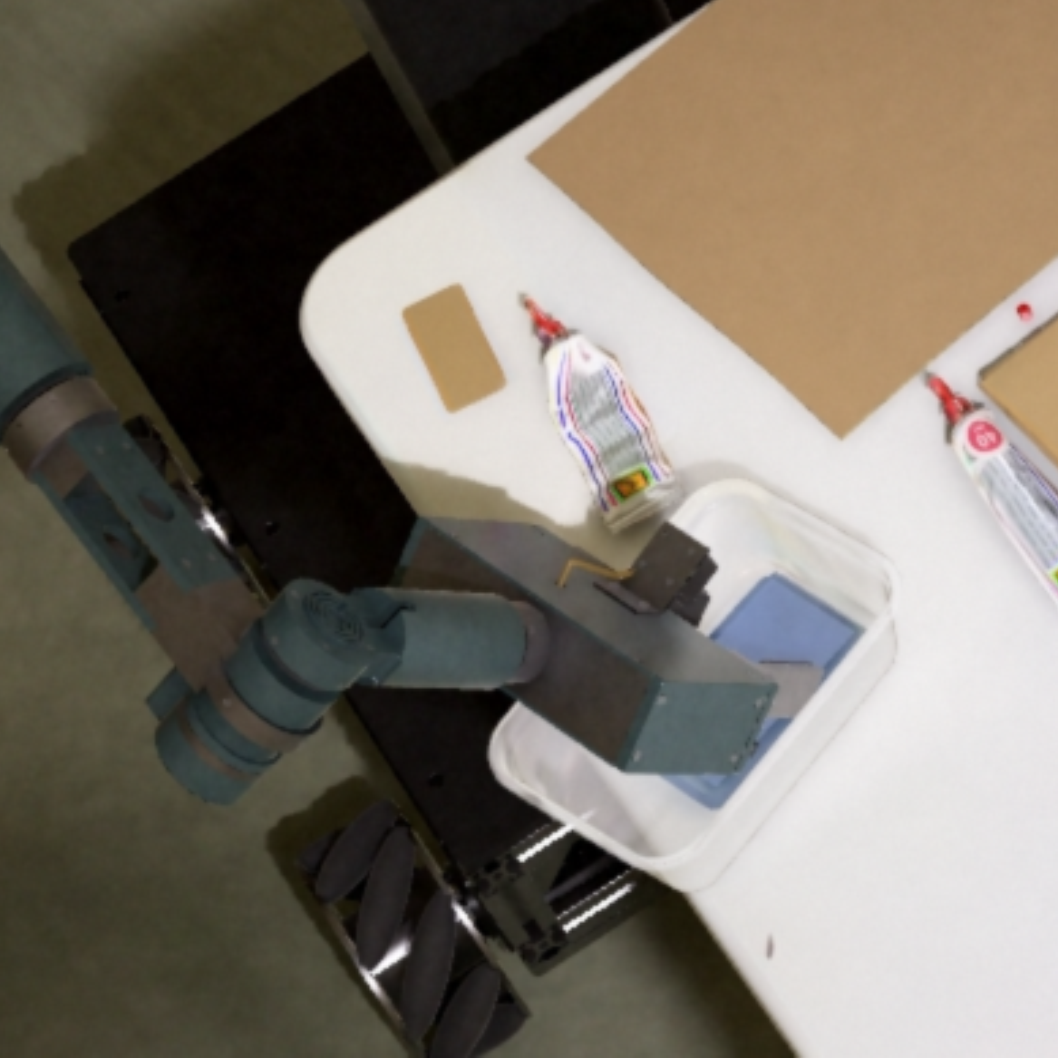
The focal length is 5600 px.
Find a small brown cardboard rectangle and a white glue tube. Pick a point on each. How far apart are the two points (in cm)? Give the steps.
Small brown cardboard rectangle: pixel (441, 330), depth ≈ 267.2 cm
White glue tube: pixel (610, 425), depth ≈ 261.0 cm
Gap across the image ≈ 9.3 cm
Depth gap = 267.2 - 261.0 = 6.2 cm
Straight-line distance = √(gap across the image² + depth gap²) = √(9.3² + 6.2²) = 11.2 cm
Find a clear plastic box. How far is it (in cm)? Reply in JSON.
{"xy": [722, 518], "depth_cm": 251.7}
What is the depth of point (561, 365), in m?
2.622
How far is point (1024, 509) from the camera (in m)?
2.500
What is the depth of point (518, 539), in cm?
242.3
